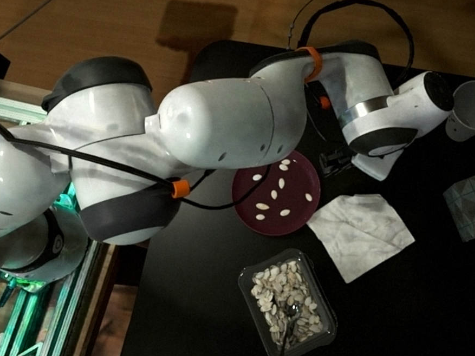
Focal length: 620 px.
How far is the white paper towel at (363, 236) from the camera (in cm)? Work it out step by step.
Real span ≈ 15.9 cm
Opposite edges: (337, 196), (381, 262)
Apparent span = √((381 - 337)² + (262 - 196)²) = 79 px
Distance from the camera = focal length · real span / apparent span = 620 · 15.9 / 79 = 124.8 cm
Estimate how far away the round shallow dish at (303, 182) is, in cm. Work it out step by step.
Real span ≈ 18.0 cm
Opposite edges: (255, 231), (313, 165)
Apparent span = √((313 - 255)² + (231 - 165)²) = 88 px
Distance from the camera = focal length · real span / apparent span = 620 · 18.0 / 88 = 126.8 cm
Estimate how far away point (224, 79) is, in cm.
72.7
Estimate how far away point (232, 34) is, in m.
2.175
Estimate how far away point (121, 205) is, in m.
0.654
